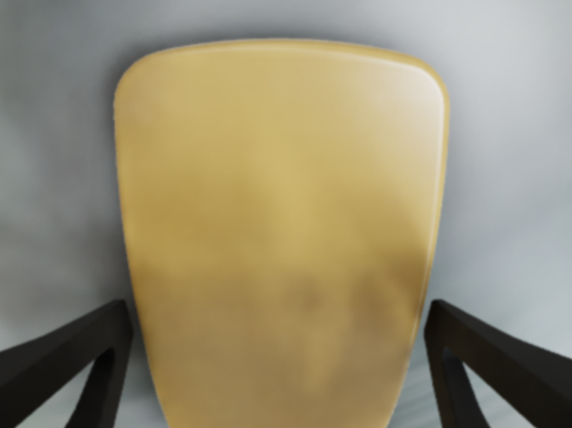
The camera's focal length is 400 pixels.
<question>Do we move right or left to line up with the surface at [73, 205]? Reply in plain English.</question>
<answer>Aligning the TCP with the surface at [73, 205] requires a shift to the left.</answer>
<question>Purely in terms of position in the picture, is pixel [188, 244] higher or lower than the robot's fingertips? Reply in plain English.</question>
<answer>Pixel [188, 244] is higher in the picture.</answer>
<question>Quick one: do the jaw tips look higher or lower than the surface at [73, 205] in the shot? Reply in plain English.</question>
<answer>In the shot, the jaw tips appear lower than the surface at [73, 205].</answer>
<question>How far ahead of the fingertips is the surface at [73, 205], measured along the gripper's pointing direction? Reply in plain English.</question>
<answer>Ignoring sideways offset, the surface at [73, 205] is ahead of the fingertips along the tool axis by 0.9 centimeters.</answer>
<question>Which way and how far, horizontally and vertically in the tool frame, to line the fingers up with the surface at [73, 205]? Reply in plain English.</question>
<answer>To center the surface at [73, 205] on the tool axis, the gripper moves 6.0 centimeters left and 3.1 centimeters up.</answer>
